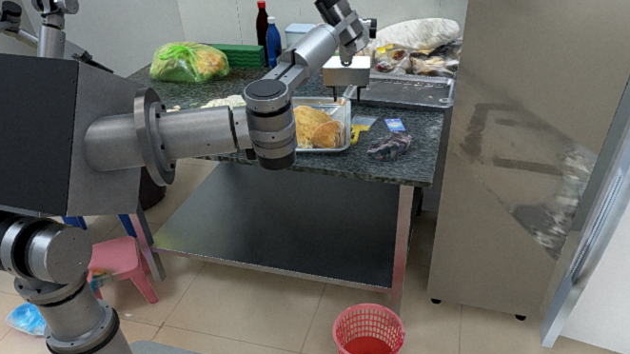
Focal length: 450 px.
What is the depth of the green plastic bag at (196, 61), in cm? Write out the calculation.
Physical size ≈ 28.5 cm
Edges: (153, 59), (228, 64)
Apparent size = sqrt((228 - 153)^2 + (64 - 59)^2) = 75 px
Distance from the camera = focal length * physical size / apparent size = 450 * 28.5 / 75 = 171.0 cm
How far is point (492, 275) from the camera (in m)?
1.687
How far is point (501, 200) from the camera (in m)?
1.484
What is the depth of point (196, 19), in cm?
212.0
